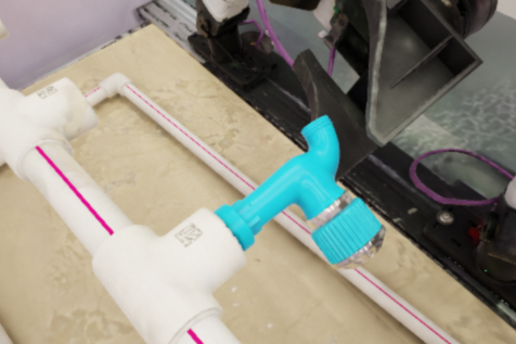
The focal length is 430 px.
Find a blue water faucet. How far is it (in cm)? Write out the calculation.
Position in the image: (339, 243)
Edge pixels: (275, 170), (353, 269)
Size in pixels = √((353 - 275)² + (269 - 170)²) = 126 px
Physical size ≈ 7.0 cm
Distance from the camera = focal length · physical size / size in pixels = 430 · 7.0 / 126 = 23.9 cm
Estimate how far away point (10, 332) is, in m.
0.580
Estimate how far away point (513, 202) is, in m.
0.457
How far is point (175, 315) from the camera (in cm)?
18.4
